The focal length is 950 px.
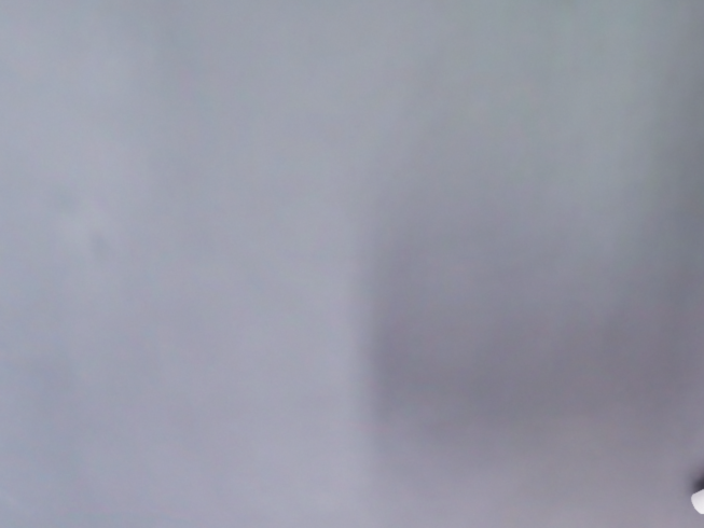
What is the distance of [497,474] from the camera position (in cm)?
15.9

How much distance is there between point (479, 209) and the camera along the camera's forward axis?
13.7cm

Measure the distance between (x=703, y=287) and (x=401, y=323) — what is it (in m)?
0.045

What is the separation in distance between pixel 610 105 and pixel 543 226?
2.0 cm

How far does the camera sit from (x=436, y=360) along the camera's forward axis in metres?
0.149

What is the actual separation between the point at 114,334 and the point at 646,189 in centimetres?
8.4

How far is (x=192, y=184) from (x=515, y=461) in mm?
70

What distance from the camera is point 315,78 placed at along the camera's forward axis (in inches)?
5.12

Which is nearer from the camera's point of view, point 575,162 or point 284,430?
point 575,162

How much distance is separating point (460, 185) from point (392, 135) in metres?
0.012

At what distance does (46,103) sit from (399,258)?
55 millimetres

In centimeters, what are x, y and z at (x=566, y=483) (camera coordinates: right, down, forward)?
(3.6, 3.7, 15.9)

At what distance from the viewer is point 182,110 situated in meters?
0.134

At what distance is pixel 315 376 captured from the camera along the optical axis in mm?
152

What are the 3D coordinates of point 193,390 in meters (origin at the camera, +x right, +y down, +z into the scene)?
(-0.026, 0.021, 0.155)

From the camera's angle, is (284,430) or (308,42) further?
(284,430)

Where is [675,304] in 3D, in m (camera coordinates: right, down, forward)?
(0.048, 0.006, 0.142)

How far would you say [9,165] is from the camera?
0.457 feet

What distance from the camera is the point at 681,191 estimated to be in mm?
134

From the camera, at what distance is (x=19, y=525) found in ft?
0.564
